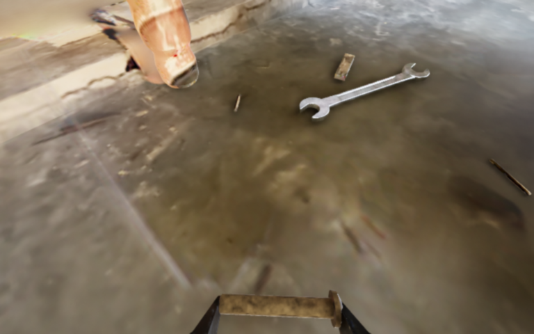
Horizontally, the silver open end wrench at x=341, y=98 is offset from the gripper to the right.
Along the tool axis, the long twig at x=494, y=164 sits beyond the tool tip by 4.1 inches.
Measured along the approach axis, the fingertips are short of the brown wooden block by 8.8 inches.
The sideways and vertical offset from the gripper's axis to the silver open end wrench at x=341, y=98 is 3.4 inches to the right and 5.2 inches up.
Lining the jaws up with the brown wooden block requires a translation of 4.2 inches to the right and 7.5 inches up.
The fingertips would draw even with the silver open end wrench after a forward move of 6.7 inches.
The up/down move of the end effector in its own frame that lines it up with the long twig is 2.3 inches up.
